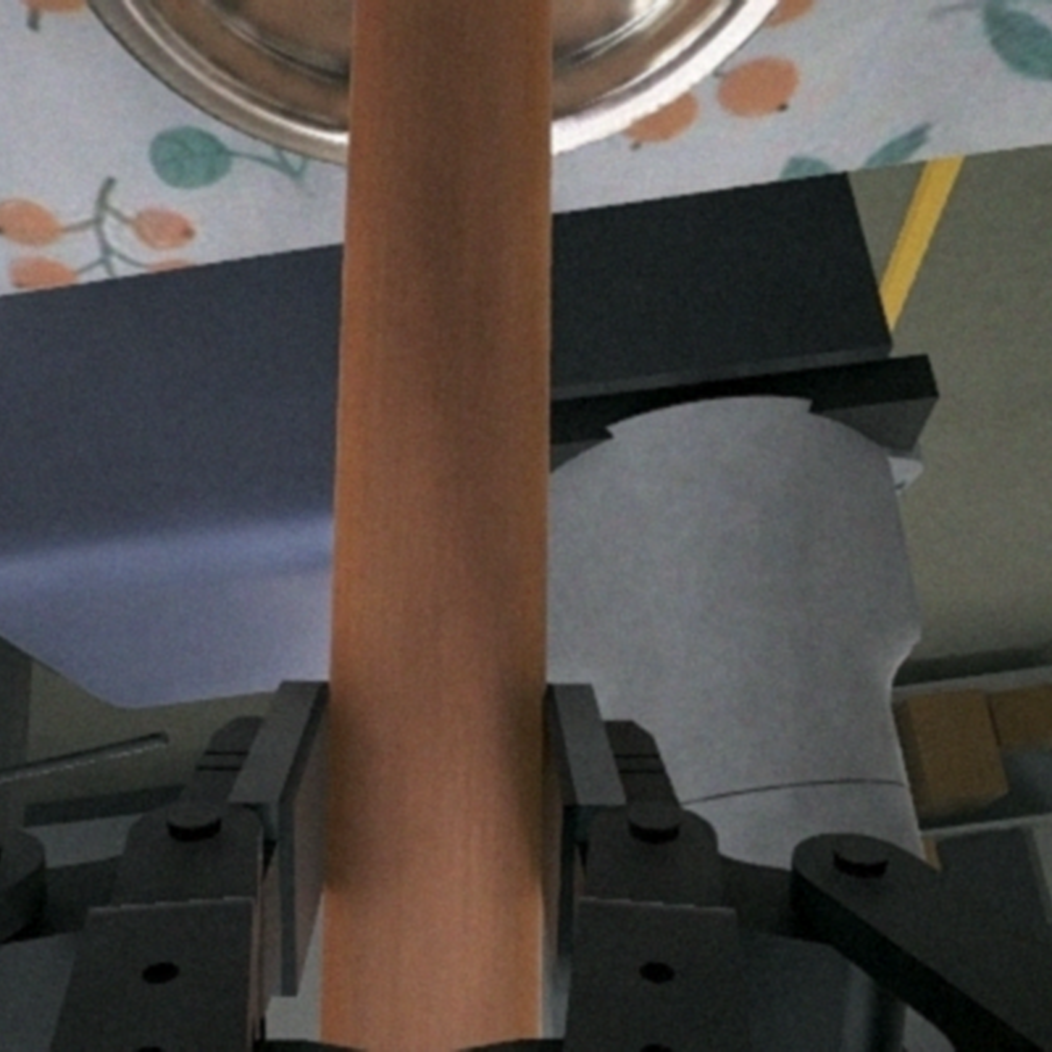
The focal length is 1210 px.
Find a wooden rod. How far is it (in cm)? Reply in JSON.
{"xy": [456, 303], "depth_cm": 14.6}
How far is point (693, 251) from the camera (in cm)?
47.1
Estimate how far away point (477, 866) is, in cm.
14.0
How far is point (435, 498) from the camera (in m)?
0.143
